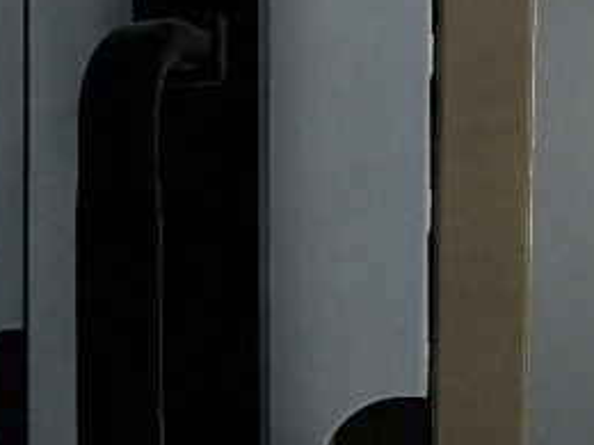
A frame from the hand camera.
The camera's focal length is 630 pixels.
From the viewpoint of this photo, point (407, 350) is 10.9cm away.
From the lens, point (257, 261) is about 10.5cm away.
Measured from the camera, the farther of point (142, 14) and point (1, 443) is point (1, 443).
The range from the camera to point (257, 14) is 10.1cm.
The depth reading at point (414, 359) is 10.9cm.
